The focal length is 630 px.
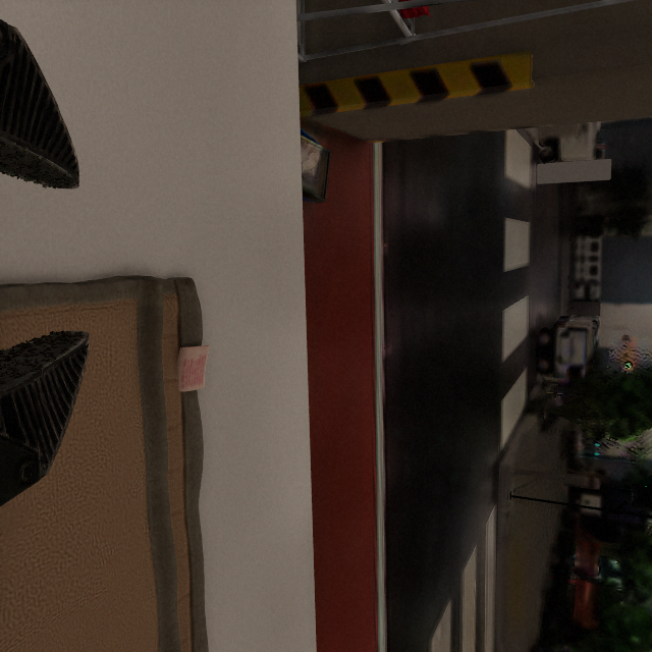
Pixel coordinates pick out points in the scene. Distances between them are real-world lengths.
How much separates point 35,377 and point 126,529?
0.753 ft

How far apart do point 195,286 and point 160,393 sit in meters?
0.073

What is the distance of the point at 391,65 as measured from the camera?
2.005 metres

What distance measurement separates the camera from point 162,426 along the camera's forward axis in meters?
0.370

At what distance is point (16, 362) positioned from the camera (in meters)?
0.164

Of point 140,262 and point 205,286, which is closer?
point 140,262

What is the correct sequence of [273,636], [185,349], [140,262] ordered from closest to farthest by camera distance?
1. [140,262]
2. [185,349]
3. [273,636]

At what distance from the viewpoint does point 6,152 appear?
152 mm

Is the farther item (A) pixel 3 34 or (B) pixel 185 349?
(B) pixel 185 349

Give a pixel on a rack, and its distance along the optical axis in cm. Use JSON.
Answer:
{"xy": [388, 7], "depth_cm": 161.7}

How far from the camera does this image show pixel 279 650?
53.9 centimetres

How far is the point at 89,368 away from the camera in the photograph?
1.055ft

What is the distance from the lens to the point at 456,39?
1.912 m

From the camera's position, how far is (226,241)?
0.443 metres

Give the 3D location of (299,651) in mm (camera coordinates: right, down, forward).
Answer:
(-24, 295, 573)

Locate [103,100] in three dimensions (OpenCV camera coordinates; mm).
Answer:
(-118, -120, 335)

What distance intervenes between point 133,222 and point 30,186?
0.070 meters

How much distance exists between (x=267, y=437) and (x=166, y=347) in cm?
15.2
